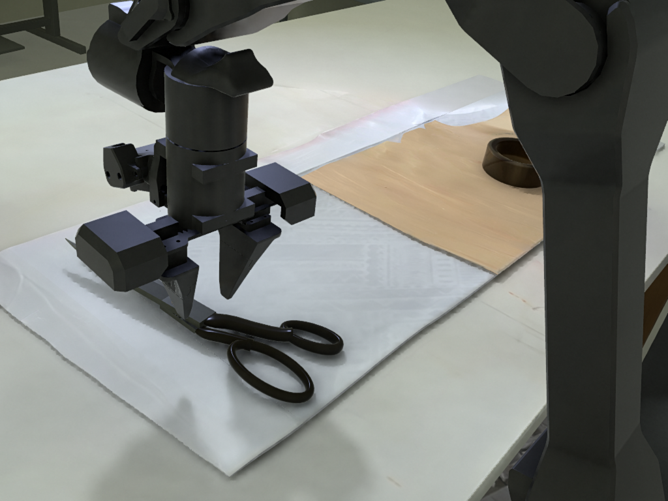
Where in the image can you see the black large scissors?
[233,323]

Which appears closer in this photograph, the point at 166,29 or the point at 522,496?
the point at 522,496

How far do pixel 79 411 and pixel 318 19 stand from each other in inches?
44.20

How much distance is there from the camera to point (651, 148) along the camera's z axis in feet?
1.017

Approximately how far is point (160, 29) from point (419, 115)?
2.358 ft

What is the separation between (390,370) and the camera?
622mm

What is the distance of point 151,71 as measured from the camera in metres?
0.487

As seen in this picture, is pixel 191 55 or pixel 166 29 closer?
pixel 166 29

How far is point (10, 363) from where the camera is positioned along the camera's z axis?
0.569m

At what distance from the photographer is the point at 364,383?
60.5 centimetres

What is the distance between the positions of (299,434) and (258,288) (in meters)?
0.180

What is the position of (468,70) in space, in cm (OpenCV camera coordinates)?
(25.6, -34.2, 132.9)

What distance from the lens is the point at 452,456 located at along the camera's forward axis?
55.1cm

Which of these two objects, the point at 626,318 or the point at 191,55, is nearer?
the point at 626,318

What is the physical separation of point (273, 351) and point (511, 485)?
0.271 metres

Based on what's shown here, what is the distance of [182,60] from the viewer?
45.7 centimetres

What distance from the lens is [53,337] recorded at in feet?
1.955

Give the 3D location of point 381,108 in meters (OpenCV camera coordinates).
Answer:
(0.077, -0.227, 1.118)
